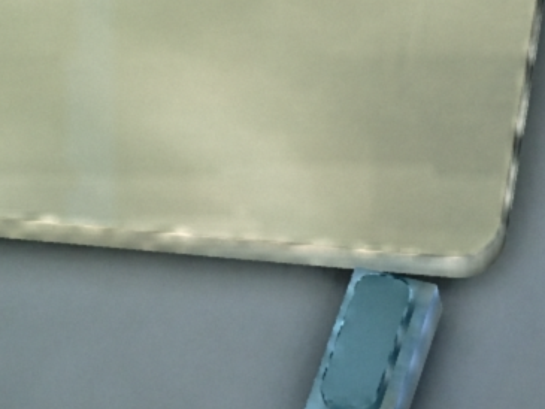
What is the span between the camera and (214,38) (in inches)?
19.66

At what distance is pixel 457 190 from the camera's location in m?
0.474

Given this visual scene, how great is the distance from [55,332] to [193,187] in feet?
0.125

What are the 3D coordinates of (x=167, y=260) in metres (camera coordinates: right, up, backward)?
(-0.020, -0.011, -0.487)

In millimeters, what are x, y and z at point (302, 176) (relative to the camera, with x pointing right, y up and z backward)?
(6, 5, -481)

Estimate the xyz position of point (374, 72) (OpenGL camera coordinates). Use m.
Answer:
(0.020, 0.025, -0.490)

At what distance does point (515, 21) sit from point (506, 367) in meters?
0.070

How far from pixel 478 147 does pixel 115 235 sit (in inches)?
2.79

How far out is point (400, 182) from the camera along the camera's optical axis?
0.477m

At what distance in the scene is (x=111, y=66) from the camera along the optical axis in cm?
50.0

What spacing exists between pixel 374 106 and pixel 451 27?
0.074 ft

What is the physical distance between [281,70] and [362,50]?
0.053 ft

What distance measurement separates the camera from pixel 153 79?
19.56 inches

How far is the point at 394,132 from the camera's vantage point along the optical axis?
0.483 m

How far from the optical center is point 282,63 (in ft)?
1.621

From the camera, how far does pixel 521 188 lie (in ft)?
1.580

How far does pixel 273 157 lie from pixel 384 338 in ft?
0.158

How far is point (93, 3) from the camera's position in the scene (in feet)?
1.667
